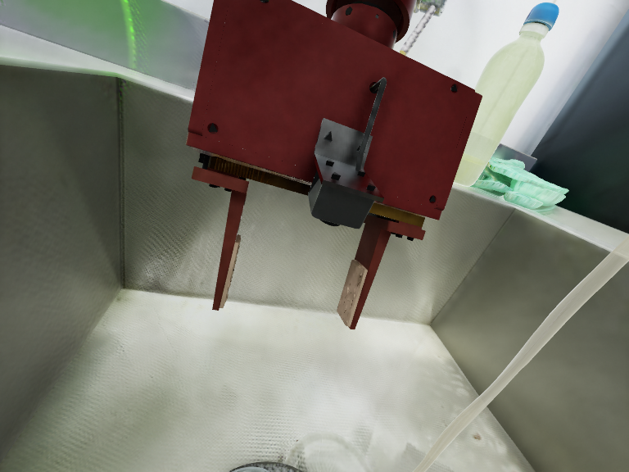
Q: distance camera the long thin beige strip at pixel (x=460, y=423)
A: 5.9 inches
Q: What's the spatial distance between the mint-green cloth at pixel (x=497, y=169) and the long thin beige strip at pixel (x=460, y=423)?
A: 15.2 inches
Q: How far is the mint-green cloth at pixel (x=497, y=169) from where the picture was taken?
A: 15.8 inches
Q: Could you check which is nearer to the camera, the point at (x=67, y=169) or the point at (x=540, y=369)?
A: the point at (x=67, y=169)
